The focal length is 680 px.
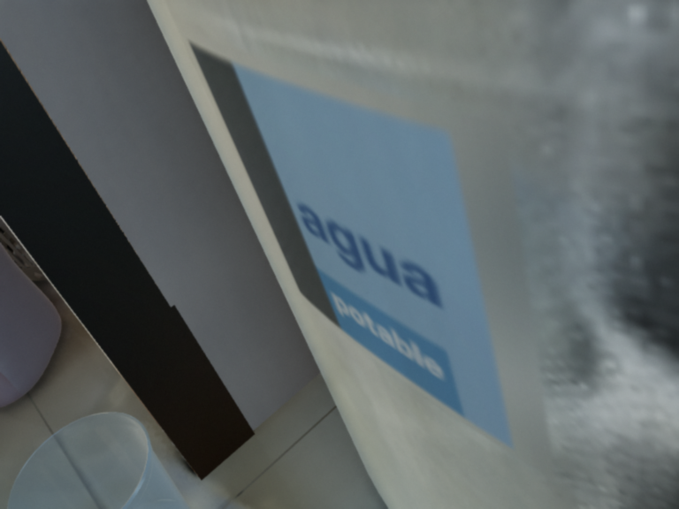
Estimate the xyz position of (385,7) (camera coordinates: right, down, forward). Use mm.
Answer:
(11, -58, 161)

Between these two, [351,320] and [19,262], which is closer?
[351,320]

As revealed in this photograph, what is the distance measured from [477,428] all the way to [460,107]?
0.518 feet

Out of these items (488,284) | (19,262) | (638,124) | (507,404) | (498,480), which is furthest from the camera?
(19,262)

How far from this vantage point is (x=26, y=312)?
807 mm

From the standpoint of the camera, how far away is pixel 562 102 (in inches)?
5.61

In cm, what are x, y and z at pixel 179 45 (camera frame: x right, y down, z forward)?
(-6.9, -9.0, 29.5)

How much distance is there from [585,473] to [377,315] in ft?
0.325

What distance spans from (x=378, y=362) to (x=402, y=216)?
0.404 feet

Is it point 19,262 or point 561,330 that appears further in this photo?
point 19,262

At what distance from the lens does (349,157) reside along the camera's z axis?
219mm

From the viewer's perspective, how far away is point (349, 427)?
1.650ft

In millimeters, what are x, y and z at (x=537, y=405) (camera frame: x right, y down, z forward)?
(67, 51, 230)

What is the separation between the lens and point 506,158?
164 millimetres

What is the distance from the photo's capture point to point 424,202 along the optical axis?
202mm

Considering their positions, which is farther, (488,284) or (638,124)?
(488,284)

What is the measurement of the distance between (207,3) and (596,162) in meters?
0.148

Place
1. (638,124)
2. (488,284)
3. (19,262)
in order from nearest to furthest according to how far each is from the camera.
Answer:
(638,124) < (488,284) < (19,262)

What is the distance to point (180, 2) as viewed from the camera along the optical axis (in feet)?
0.832

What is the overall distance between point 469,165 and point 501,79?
3.0 cm

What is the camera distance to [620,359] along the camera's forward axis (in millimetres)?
185

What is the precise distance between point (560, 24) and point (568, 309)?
0.083m

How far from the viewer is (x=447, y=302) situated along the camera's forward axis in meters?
0.230
